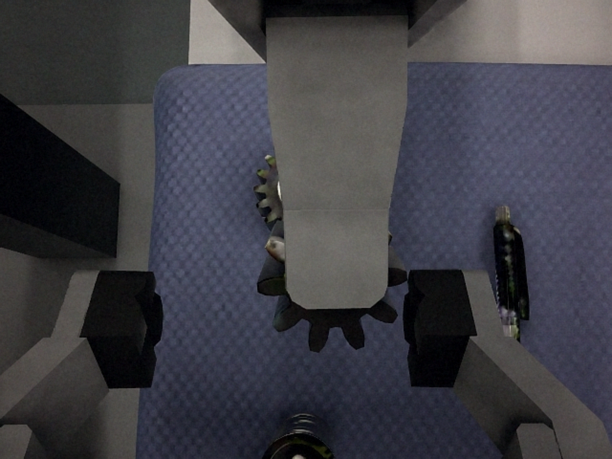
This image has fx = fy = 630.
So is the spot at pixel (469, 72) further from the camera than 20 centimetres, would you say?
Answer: Yes
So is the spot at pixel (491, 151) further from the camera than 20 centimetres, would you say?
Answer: Yes
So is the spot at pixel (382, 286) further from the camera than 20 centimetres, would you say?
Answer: No
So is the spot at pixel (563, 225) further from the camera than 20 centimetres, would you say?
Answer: Yes
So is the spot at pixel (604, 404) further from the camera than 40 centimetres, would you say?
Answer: No
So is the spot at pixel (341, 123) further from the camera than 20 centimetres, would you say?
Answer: No
